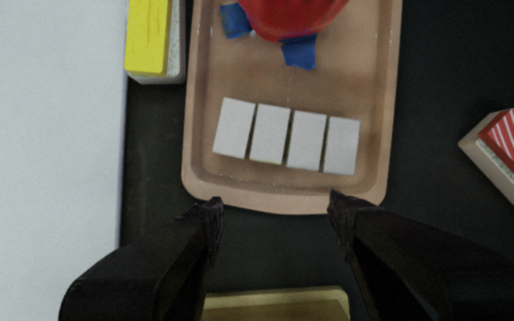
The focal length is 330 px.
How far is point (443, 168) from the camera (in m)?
0.250
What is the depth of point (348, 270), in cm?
24.9
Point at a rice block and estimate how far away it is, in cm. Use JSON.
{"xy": [178, 15], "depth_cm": 22.8}
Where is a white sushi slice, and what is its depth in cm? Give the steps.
Pixel: (275, 117)
Edges: (264, 162), (274, 106)
Apparent span = √((274 - 264)² + (162 - 106)²) = 57 px
Real span ≈ 3.7 cm
Depth = focal length × real span / apparent span = 330 × 3.7 / 57 = 21.4 cm
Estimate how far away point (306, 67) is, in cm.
24.4
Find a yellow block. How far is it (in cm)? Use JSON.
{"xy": [154, 14], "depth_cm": 21.6}
